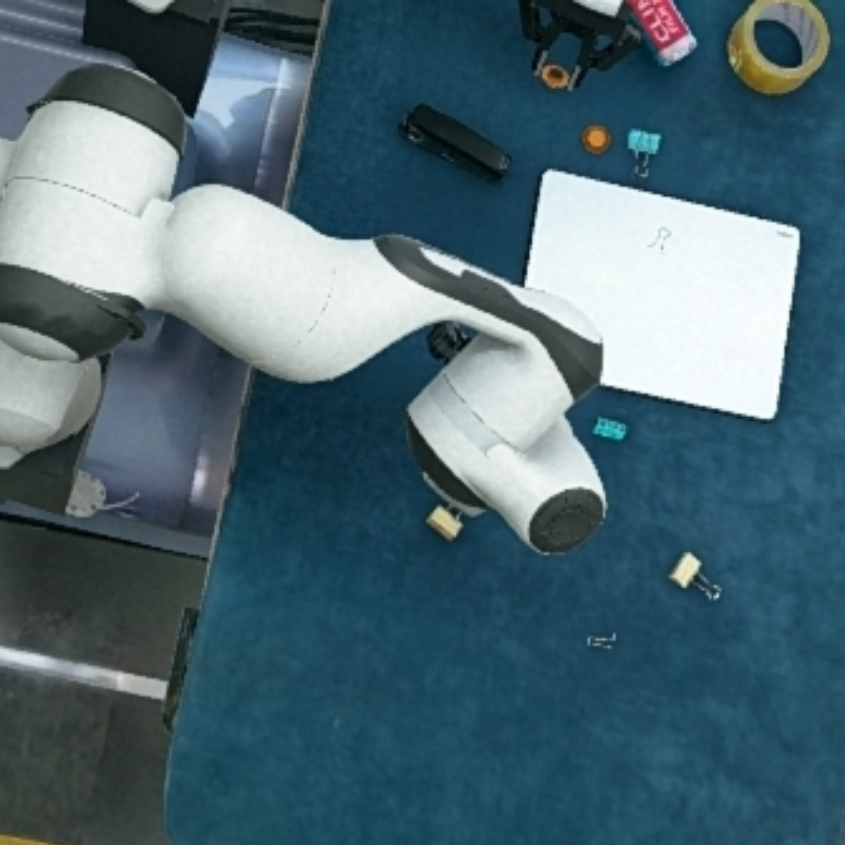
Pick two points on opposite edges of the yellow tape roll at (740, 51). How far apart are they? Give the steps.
True size ≈ 10.8 cm
Edges: (728, 46), (827, 46)
Size in pixels = 827 - 728 = 99 px
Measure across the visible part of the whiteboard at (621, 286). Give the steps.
True size ≈ 30.2 cm
Edges: (524, 266), (791, 323)
Size in pixels = √((791 - 524)² + (323 - 266)²) = 273 px
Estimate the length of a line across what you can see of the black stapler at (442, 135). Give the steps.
True size ≈ 12.3 cm
Edges: (403, 116), (506, 168)
Size in pixels = √((506 - 403)² + (168 - 116)²) = 115 px
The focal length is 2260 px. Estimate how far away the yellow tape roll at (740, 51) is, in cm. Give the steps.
Distance from the camera = focal length × true size / size in pixels = 2260 × 10.8 / 99 = 246.5 cm
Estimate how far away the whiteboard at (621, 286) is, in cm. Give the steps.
Distance from the camera = focal length × true size / size in pixels = 2260 × 30.2 / 273 = 250.0 cm
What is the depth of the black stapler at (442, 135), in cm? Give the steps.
Distance from the camera = focal length × true size / size in pixels = 2260 × 12.3 / 115 = 241.7 cm
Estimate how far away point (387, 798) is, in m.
2.288
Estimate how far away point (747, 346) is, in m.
2.463
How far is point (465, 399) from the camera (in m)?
1.833
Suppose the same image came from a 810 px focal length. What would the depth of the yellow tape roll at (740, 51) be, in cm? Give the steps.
Distance from the camera = focal length × true size / size in pixels = 810 × 10.8 / 99 = 88.4 cm
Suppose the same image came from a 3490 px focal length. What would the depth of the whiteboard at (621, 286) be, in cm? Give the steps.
Distance from the camera = focal length × true size / size in pixels = 3490 × 30.2 / 273 = 386.1 cm
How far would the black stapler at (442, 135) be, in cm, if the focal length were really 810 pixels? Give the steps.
Distance from the camera = focal length × true size / size in pixels = 810 × 12.3 / 115 = 86.6 cm
